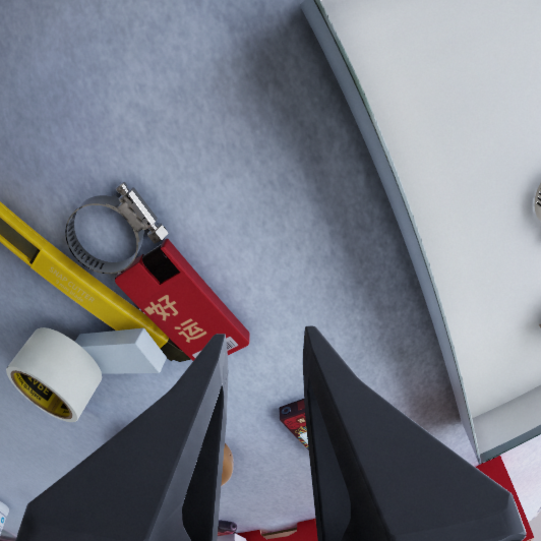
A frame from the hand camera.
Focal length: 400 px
> Camera distance of the white tape roll at (63, 394)?
18.0cm.
> What's the distance to the red printed box at (167, 306) from the camera position?
19.0cm.
> Which one is more in the foreground, the yellow utility knife at (16, 231) or the white rectangular block at (118, 353)?
The yellow utility knife.
> What's the range from the camera to the point at (521, 42)?
13.0cm.
